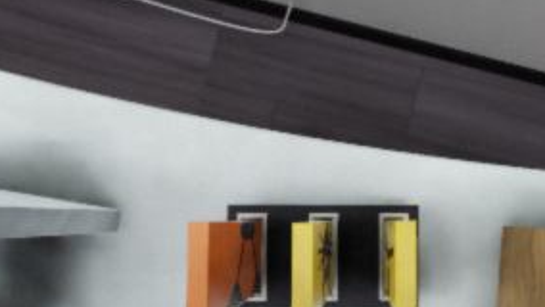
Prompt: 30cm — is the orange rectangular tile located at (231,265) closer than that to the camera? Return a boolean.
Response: True

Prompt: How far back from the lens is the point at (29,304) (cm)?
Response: Roughly 26.4cm.

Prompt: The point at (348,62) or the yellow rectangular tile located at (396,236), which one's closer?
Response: The yellow rectangular tile located at (396,236).

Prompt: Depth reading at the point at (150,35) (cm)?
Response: Roughly 102.7cm.

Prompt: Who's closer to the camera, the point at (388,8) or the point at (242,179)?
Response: The point at (242,179).

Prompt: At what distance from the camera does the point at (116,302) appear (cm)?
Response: Roughly 25.3cm.

